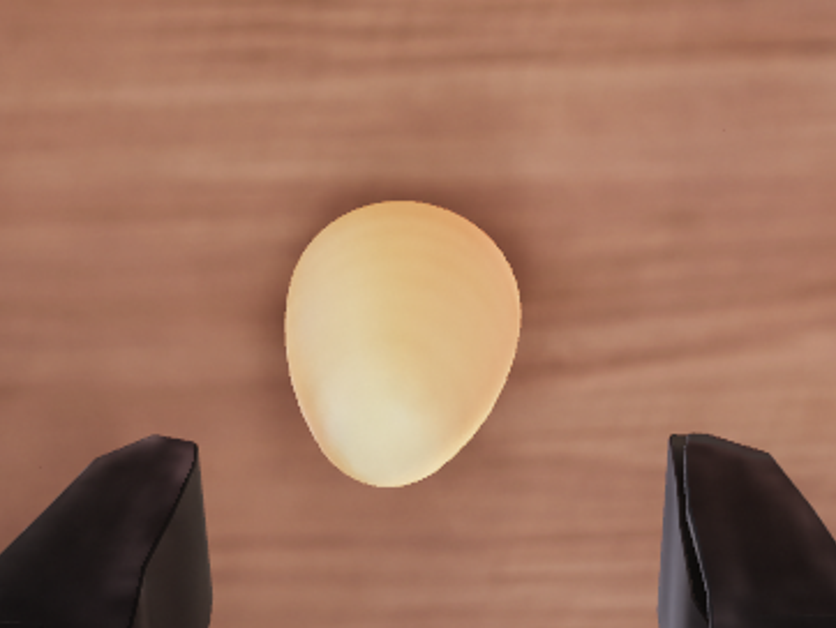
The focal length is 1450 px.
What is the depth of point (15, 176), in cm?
21.0
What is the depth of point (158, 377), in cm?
22.3
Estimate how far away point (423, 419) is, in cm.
17.8
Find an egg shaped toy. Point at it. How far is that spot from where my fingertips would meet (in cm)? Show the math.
Where the fingertips would meet: at (435, 529), depth ≈ 16.4 cm
Egg shaped toy: at (407, 282), depth ≈ 19.1 cm
Ahead = object depth - fingertip depth = 19.1 - 16.4 = 2.7 cm
Right of the fingertips ≈ -0.5 cm
Down from the fingertips ≈ -2.9 cm
Straight-line distance = √(ahead² + right² + down²) = √(2.7² + (-0.5)² + (-2.9)²) = 4.0 cm
